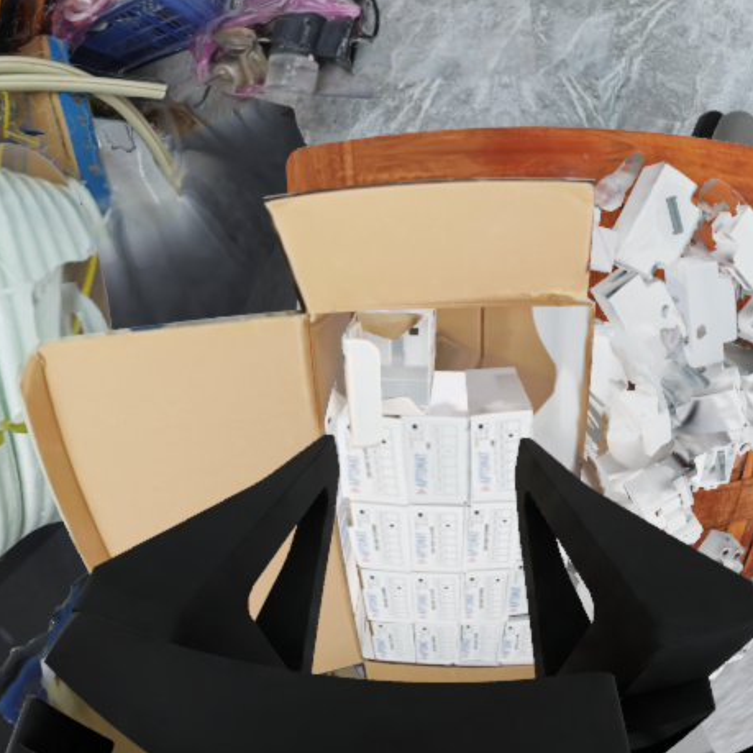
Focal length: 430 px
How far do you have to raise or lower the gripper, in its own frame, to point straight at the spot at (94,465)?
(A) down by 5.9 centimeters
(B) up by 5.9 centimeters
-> (A) down by 5.9 centimeters
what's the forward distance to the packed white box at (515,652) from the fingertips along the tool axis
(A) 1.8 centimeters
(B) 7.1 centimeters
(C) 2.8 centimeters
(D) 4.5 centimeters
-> (D) 4.5 centimeters
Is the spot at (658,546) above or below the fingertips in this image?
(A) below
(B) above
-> (A) below
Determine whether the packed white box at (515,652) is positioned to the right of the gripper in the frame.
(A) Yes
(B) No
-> (A) Yes
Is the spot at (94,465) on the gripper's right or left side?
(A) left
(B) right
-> (A) left
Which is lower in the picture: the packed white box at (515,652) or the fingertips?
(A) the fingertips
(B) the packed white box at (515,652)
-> (B) the packed white box at (515,652)
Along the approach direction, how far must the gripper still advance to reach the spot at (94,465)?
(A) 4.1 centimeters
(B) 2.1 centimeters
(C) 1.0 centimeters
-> (A) 4.1 centimeters
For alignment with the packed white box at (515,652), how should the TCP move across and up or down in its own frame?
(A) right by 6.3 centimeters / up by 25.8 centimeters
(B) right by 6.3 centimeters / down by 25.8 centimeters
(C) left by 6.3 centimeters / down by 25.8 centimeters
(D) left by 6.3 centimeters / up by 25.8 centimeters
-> (B) right by 6.3 centimeters / down by 25.8 centimeters
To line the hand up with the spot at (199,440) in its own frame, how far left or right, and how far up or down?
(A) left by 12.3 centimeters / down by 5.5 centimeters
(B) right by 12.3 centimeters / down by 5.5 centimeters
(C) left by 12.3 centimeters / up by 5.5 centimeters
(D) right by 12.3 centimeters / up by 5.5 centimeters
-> (A) left by 12.3 centimeters / down by 5.5 centimeters
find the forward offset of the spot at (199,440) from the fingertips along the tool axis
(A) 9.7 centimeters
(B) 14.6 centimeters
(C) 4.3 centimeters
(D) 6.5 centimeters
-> (D) 6.5 centimeters
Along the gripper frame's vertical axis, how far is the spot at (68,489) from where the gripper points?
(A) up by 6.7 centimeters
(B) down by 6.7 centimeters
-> (B) down by 6.7 centimeters
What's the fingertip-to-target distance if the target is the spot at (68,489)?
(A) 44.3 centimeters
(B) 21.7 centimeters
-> (B) 21.7 centimeters
